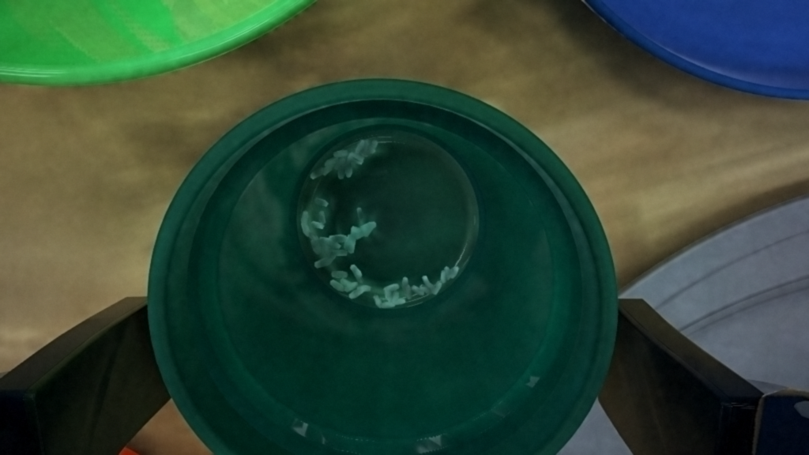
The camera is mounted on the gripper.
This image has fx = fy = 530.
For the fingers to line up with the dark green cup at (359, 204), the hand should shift 0.4in left.
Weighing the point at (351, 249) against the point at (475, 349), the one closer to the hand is the point at (475, 349).
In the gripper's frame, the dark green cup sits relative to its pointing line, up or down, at 0.7in up.
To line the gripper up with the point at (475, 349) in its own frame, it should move 0.8in right and 0.4in down.
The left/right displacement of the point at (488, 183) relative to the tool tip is 1.0in right.
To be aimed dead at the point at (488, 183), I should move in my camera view up.
